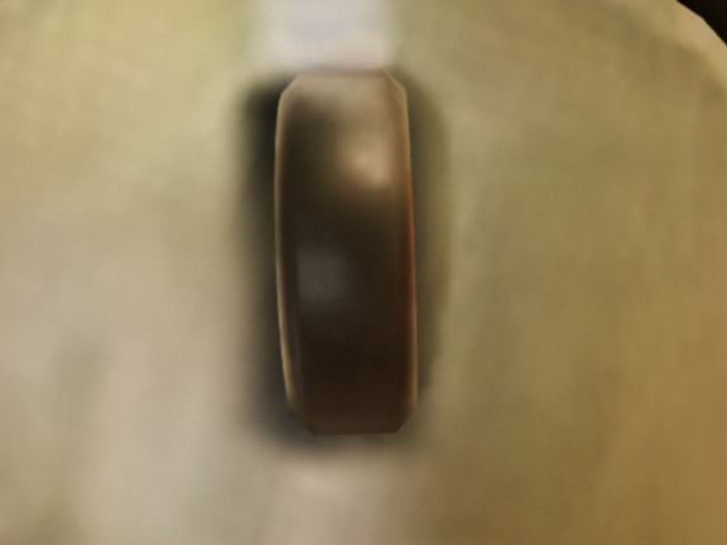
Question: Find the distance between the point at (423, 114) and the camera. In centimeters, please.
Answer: 6.5 centimeters.

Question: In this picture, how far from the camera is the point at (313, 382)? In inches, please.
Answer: 2.3 inches.

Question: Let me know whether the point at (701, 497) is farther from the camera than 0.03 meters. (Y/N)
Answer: Y.

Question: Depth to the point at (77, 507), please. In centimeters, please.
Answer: 6.3 centimeters.

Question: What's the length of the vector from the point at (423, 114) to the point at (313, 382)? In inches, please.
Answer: 0.7 inches.

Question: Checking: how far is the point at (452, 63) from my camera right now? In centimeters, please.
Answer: 6.6 centimeters.

